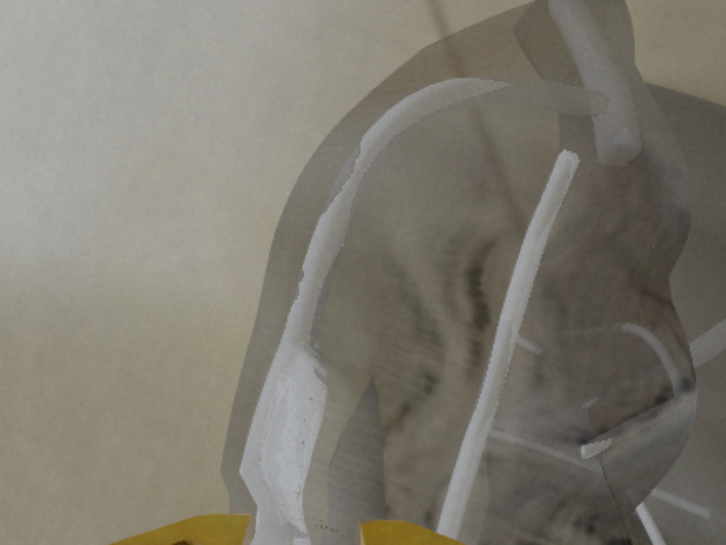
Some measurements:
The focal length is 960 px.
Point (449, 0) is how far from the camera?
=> 217 millimeters
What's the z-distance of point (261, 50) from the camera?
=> 243 millimeters
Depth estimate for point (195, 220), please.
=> 252 millimeters
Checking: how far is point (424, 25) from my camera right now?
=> 220 millimeters
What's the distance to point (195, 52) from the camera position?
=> 253 millimeters
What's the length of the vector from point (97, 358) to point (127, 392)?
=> 15 millimeters
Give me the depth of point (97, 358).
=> 269 millimeters
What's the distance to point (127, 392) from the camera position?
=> 263 millimeters
